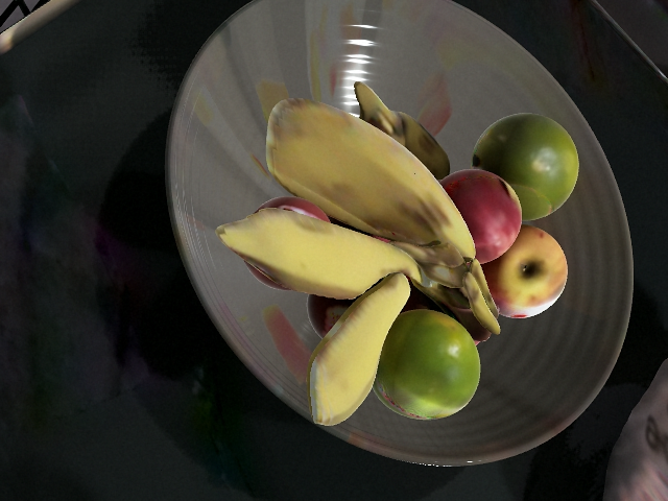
[request] Distance of the point at (152, 398) relative to the red apple seen at (486, 222), in m? Round it. Reply in plain English.
[reply] The actual distance between the red apple seen at (486, 222) and the point at (152, 398) is close to 0.25 metres.
[request] Distance of the point at (508, 1) relative to the point at (399, 472), in m? Round it. Reply in plain English.
[reply] The actual distance between the point at (399, 472) and the point at (508, 1) is close to 0.43 metres.
[request] Distance of the point at (7, 268) relative to the point at (554, 134), in m? Round it. Reply in plain English.
[reply] The actual distance between the point at (554, 134) and the point at (7, 268) is close to 0.39 metres.
[request] Distance of the point at (585, 70) relative to the point at (400, 116), in m? Round it. Reply in plain English.
[reply] The actual distance between the point at (400, 116) and the point at (585, 70) is close to 0.23 metres.
[request] Is distance camera to the red apple seen at (486, 222) smaller than 0.4 metres?
[reply] no
[request] Does the point at (400, 116) or the point at (7, 268) sit farther from the camera? Reply in plain English.
[reply] Comparing the point at (400, 116) with the point at (7, 268), the object at greater depth is the point at (400, 116).
[request] Which is at less depth: the point at (508, 1) or the point at (152, 398)? Reply in plain English.
[reply] Comparing how far the point at (508, 1) and the point at (152, 398) are from the camera, the nearer is the point at (152, 398).
[request] From the camera's point of view, which is nearer: the point at (585, 70) or the point at (554, 134)? Reply in plain English.
[reply] Of the point at (585, 70) and the point at (554, 134), nearest the camera position is the point at (554, 134).
